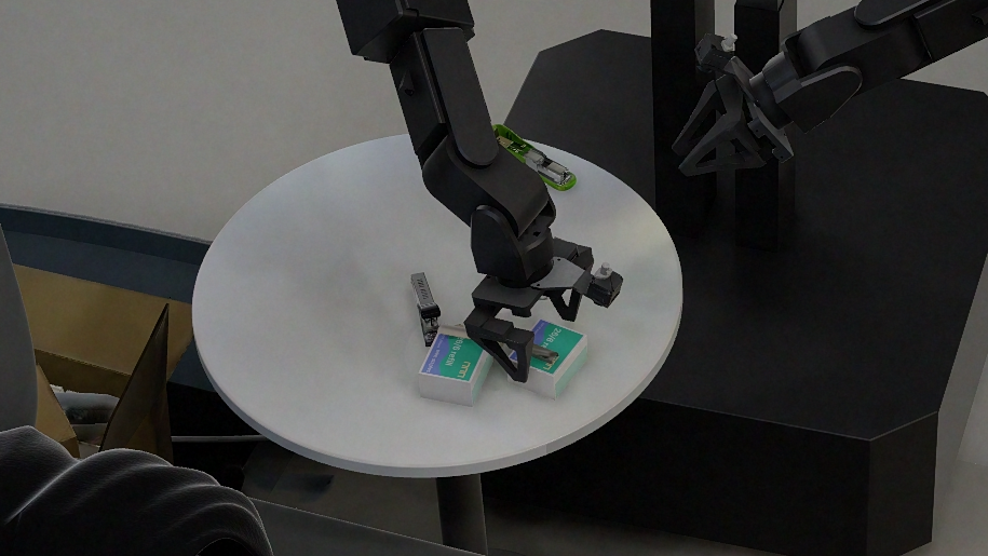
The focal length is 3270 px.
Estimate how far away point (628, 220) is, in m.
3.38
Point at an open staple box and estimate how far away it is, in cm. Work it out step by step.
Pixel: (456, 367)
Opposite edges: (426, 354), (484, 380)
Apparent size = √((484 − 426)² + (380 − 354)²) = 64 px
True size ≈ 6.2 cm
Distance from the camera = focal length × true size / apparent size = 3270 × 6.2 / 64 = 316.8 cm
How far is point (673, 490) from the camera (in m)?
3.65
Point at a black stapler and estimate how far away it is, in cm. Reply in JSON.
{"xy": [431, 315], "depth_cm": 322.1}
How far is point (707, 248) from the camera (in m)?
3.74
